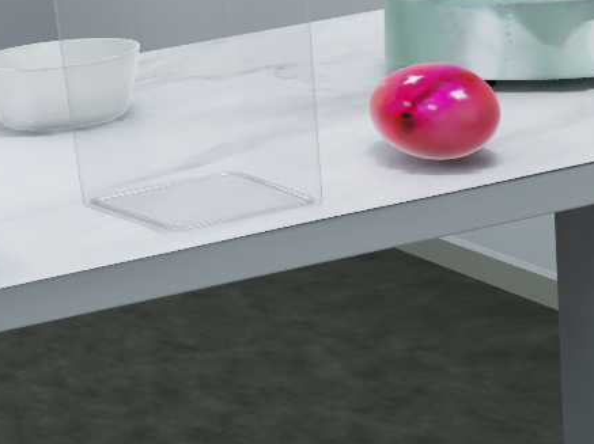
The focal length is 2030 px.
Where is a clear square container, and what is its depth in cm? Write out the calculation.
Location: (199, 121)
Edges: (65, 80), (311, 45)
Apparent size = sqrt((311 - 65)^2 + (80 - 45)^2) = 248 px
True size ≈ 14.5 cm
Distance = focal length * true size / apparent size = 2030 * 14.5 / 248 = 118.7 cm
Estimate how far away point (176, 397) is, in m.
3.045
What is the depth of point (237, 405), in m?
2.979
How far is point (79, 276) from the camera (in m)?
1.074
